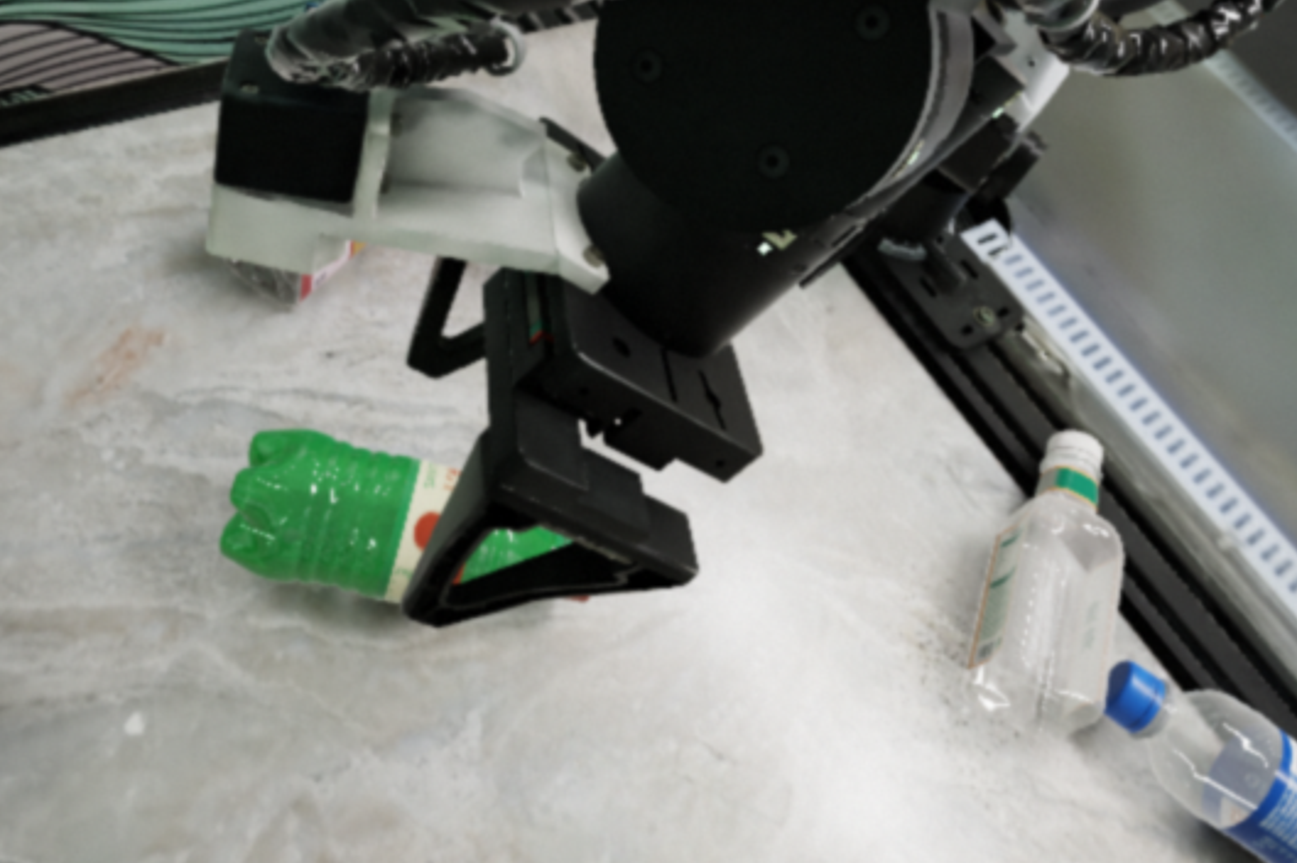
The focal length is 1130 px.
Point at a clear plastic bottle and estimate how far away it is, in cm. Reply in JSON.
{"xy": [1035, 604], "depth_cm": 54.0}
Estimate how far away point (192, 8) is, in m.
0.692
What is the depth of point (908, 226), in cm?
69.7
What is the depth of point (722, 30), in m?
0.182
